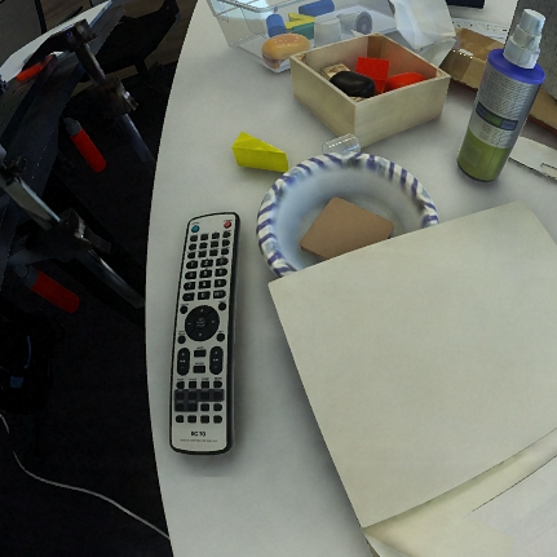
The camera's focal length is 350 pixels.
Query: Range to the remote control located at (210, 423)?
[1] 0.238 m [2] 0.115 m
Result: 1
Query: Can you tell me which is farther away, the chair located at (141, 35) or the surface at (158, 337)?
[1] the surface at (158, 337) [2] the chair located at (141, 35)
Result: 2
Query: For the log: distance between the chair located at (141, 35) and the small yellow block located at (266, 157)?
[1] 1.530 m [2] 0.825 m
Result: 1
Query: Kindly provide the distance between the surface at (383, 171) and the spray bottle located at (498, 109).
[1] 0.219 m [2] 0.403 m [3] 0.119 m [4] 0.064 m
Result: 3
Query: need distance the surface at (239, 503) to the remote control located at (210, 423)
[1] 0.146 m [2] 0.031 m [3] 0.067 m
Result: 3
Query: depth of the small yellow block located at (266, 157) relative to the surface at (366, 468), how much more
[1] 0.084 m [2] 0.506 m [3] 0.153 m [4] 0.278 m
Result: 3
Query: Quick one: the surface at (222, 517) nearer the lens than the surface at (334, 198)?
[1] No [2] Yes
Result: 2
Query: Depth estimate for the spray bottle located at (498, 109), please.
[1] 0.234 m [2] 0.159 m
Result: 1
